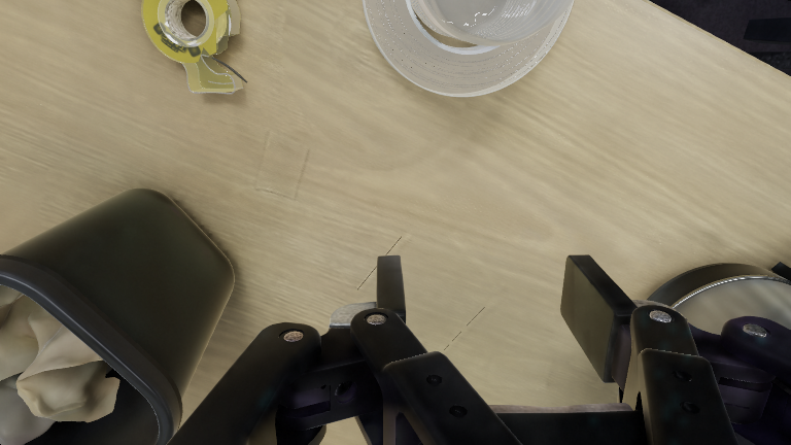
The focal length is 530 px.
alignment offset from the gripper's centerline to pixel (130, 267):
left 16.8cm, down 4.5cm
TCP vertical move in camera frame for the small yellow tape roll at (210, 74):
up
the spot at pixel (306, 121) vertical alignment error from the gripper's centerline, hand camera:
up 1.6cm
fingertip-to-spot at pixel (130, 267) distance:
20.4cm
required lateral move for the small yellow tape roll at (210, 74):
left
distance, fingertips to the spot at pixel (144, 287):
19.8cm
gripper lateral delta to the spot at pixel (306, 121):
left 8.4cm
